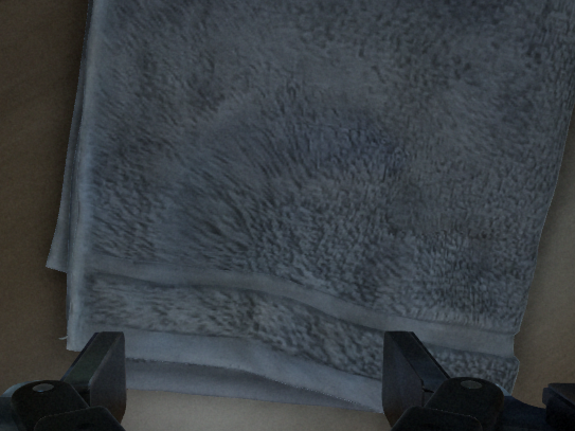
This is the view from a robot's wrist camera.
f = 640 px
How far does the spot at (449, 83) lie from the point of view of this shot?
=> 22.6 centimeters.
Give the 3D distance separating the spot at (482, 177) and the spot at (100, 303).
=> 14.4 centimeters.
I'm checking: the spot at (42, 56) further than 10 centimeters from the camera? Return a boolean.
=> True
How far from the camera would you say the spot at (105, 171) is?
=> 21.8 centimeters.
